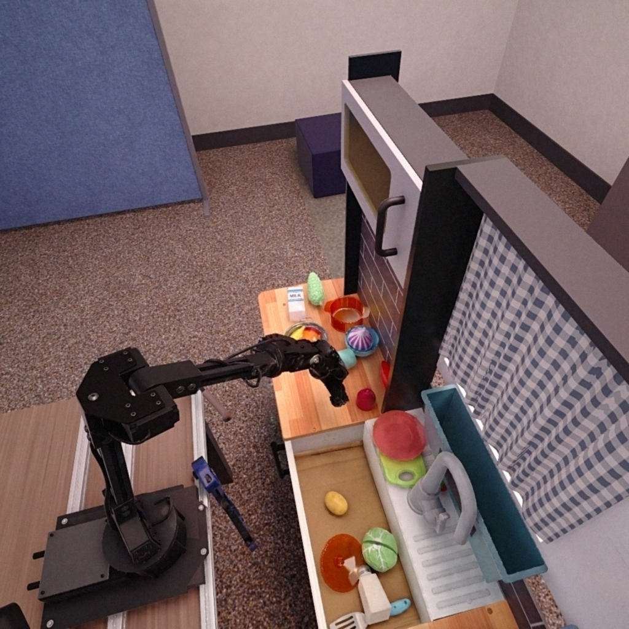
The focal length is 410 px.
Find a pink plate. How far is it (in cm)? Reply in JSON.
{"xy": [405, 435], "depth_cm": 76.1}
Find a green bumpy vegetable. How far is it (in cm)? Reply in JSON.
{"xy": [316, 297], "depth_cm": 96.8}
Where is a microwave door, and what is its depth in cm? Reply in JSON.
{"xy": [376, 190], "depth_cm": 59.1}
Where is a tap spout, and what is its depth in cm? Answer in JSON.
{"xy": [445, 459], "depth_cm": 53.3}
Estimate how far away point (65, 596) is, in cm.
57.7
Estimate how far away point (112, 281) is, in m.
1.854
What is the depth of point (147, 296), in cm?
178.5
